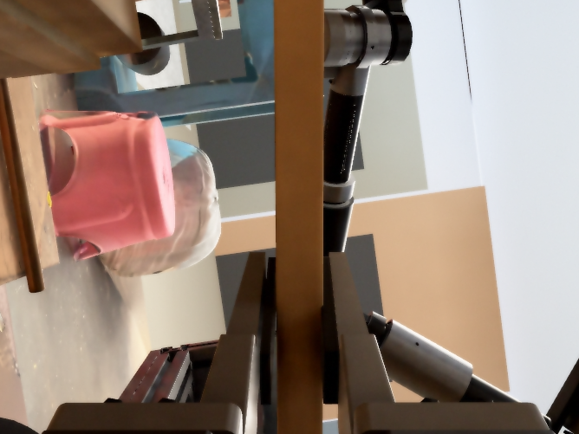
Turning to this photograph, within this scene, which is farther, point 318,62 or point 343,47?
point 343,47

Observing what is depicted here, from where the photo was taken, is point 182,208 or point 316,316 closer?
point 316,316

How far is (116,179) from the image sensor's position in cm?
162.9

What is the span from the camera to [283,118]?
14.3 centimetres

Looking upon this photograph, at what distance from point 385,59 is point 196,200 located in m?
1.439

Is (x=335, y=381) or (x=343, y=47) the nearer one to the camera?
(x=335, y=381)

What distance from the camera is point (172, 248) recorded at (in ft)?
6.722

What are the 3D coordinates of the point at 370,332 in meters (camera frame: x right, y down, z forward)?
(0.098, 0.140, 0.826)

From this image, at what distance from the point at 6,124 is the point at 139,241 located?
3.723 ft

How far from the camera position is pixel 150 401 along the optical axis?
0.531 m

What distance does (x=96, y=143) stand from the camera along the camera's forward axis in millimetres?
1648

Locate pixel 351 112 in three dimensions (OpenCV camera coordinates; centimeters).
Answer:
(5.9, -10.0, 65.5)

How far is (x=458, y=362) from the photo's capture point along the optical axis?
0.835 m

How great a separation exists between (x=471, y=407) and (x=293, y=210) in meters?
0.063

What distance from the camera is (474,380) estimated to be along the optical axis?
837 mm

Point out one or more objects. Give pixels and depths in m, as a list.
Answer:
- tan panel (303, 263): 0.148 m

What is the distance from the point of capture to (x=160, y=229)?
5.641 feet

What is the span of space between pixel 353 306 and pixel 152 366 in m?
0.489
